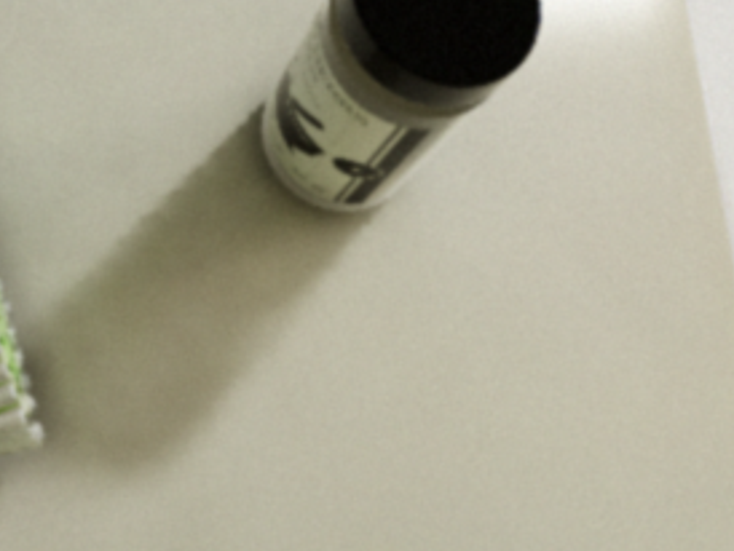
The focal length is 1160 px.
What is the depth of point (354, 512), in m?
0.30
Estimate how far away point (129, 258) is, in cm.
29.5
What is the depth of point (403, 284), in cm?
31.9
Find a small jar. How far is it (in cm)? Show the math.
Pixel: (338, 153)
Opposite edges: (286, 65), (417, 166)
Size in the image = sqrt((417 - 286)^2 + (166 - 65)^2) = 165 px
Real size: about 4.1 cm
Depth = focal length * real size / size in the image = 1160 * 4.1 / 165 = 28.8 cm
